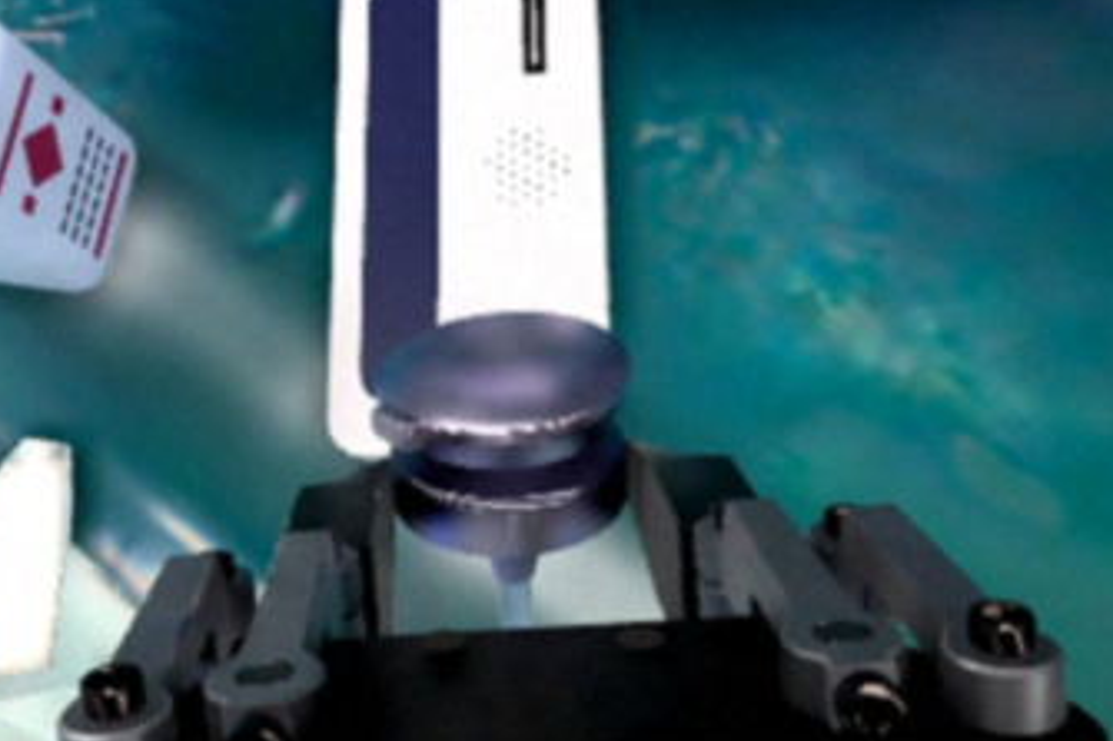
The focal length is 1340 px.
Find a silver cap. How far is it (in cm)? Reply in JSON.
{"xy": [483, 440], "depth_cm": 20.2}
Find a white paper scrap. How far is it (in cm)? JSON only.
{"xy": [21, 569], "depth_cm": 37.6}
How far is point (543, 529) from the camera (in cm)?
20.8
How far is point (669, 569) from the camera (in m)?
0.183
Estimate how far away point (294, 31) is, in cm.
42.8
